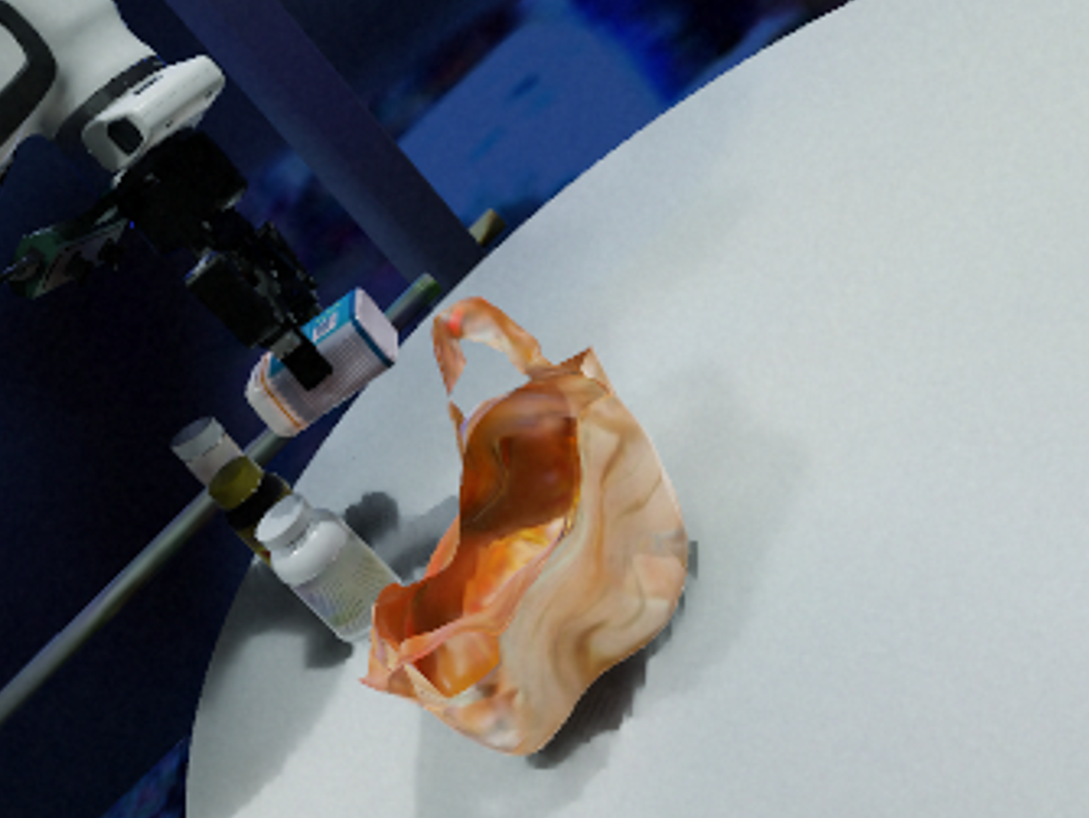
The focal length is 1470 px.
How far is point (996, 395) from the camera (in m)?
0.735
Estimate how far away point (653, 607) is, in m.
0.761
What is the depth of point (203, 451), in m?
1.101
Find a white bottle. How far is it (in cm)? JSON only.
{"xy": [347, 578], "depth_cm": 95.1}
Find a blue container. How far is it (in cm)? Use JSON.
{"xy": [343, 327], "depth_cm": 92.0}
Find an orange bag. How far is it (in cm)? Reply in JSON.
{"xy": [507, 607], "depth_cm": 70.7}
